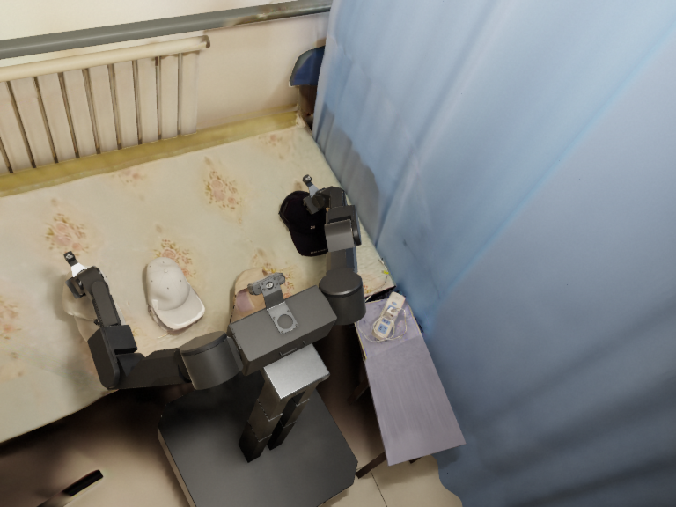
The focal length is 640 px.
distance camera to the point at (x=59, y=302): 2.2 meters
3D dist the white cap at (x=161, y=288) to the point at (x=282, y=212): 0.6 meters
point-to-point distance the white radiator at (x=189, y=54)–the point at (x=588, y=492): 2.0 meters
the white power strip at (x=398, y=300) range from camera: 2.5 meters
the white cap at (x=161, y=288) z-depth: 2.2 meters
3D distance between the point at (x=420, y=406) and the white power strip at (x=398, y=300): 0.4 meters
